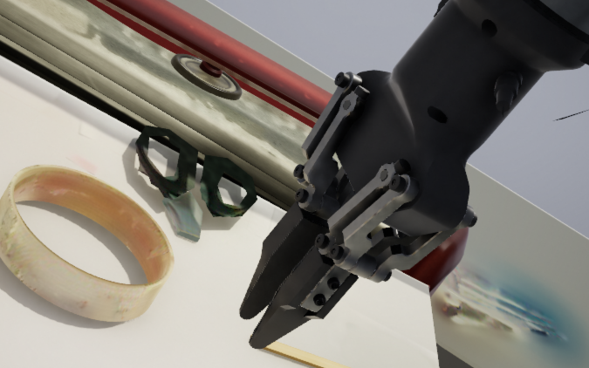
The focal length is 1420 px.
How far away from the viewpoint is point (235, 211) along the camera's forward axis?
81.6 cm

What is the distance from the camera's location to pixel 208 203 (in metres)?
0.806

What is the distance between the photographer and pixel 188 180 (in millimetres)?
815

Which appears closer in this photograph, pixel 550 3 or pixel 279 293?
pixel 550 3

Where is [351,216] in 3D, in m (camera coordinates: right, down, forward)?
(0.023, 0.013, 0.585)

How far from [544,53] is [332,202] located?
128 mm

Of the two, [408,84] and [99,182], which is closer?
[408,84]

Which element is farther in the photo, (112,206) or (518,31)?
(112,206)

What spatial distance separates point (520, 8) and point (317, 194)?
0.437 ft

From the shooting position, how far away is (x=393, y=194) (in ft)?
1.850

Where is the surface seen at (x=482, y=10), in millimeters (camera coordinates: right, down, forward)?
(72, -67, 548)

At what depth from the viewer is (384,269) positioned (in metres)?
0.595

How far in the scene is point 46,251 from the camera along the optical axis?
2.146 ft

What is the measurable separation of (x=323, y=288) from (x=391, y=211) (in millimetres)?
58

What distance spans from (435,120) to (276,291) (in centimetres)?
10.9

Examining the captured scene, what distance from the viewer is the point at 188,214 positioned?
2.609 feet

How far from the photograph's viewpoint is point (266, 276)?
0.637 m
